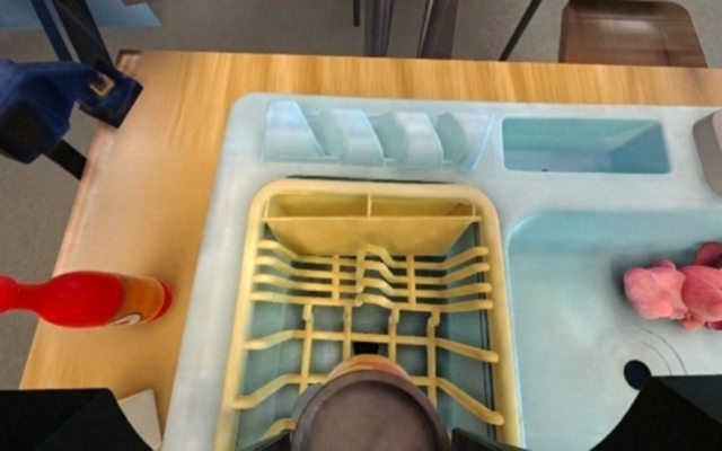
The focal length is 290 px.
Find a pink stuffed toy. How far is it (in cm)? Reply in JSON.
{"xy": [669, 288], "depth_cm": 17.9}
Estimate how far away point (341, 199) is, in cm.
16.0
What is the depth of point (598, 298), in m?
0.20
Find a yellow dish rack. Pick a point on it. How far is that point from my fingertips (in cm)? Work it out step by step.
Where the fingertips would meet: pixel (370, 438), depth ≈ 13.3 cm
Yellow dish rack: pixel (343, 220), depth ≈ 15.0 cm
Forward = object depth - fingertip depth = 15.0 - 13.3 = 1.7 cm
Right of the fingertips ≈ -1.4 cm
Down from the fingertips ≈ -10.1 cm
Total distance = sqrt(forward^2 + right^2 + down^2) = sqrt(1.7^2 + (-1.4)^2 + (-10.1)^2) = 10.3 cm
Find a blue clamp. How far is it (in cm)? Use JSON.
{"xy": [24, 134], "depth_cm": 21.4}
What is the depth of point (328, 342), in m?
0.19
